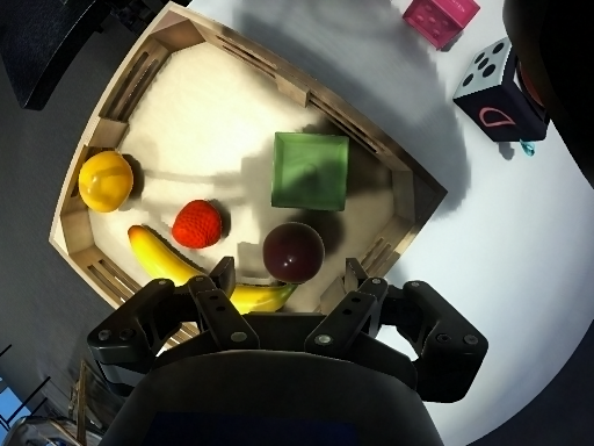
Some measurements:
* **true width of the green block at x=319, y=163:** 2.1 inches
* **the dark plum grasp width:** 2.0 inches
* **direct distance the red strawberry at x=193, y=229–the green block at x=319, y=163:** 4.5 inches
* **camera-to-yellow fruit at x=106, y=171 distance:** 7.3 inches
* **measured depth of the red strawberry:** 7.9 inches
